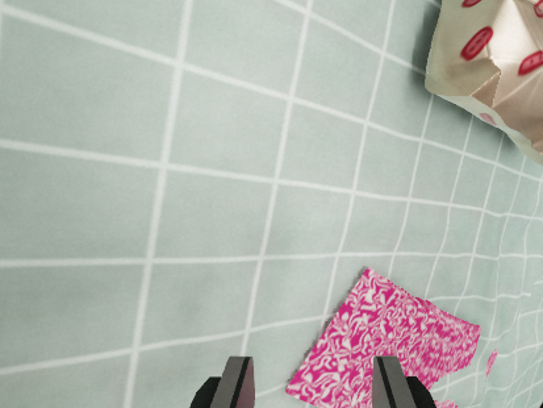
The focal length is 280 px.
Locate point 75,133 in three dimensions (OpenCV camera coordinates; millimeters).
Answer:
(-64, -25, 105)

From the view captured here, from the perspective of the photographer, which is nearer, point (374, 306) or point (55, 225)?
point (55, 225)

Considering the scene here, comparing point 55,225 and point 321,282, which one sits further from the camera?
point 321,282

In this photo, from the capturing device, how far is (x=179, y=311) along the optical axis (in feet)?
0.45

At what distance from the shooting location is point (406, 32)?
139 millimetres

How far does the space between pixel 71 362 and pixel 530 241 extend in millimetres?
367

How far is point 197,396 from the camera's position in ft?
0.29

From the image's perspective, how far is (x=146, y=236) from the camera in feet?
0.40

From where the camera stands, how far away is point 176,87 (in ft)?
0.36

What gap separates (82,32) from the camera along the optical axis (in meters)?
0.10

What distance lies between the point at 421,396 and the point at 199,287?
9.5 cm

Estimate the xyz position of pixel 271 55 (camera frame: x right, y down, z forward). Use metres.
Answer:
(0.001, -0.066, 0.119)

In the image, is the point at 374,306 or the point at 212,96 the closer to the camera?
the point at 212,96

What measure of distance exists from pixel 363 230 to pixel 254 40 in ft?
0.39

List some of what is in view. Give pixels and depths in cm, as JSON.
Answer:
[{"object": "gold foil bag", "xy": [488, 71], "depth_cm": 11.1}, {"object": "pink patterned sheet", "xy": [429, 357], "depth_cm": 21.8}]

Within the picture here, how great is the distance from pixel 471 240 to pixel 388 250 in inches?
3.78

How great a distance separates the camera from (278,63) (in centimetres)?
12.1

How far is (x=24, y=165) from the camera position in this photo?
103 millimetres
